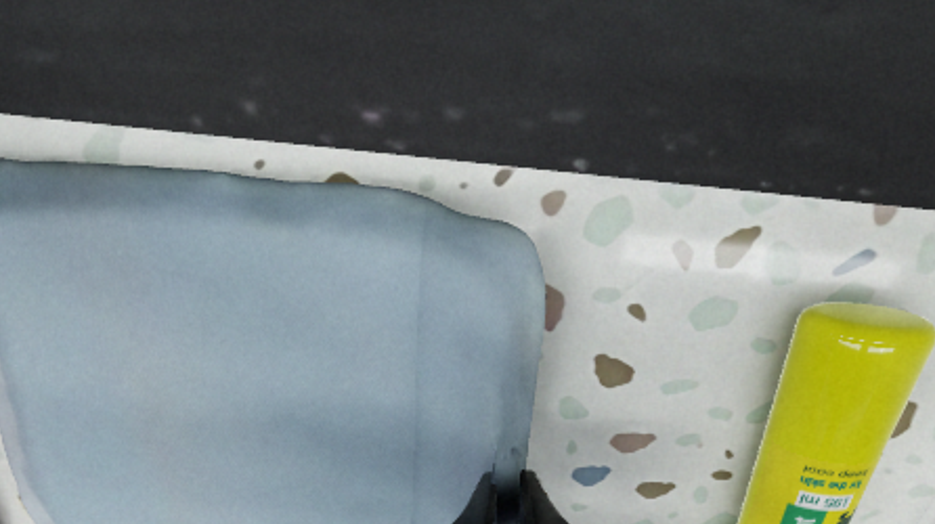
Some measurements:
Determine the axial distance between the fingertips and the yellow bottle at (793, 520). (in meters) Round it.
0.02 m
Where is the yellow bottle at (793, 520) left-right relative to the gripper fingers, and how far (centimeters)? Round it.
Right 12 cm
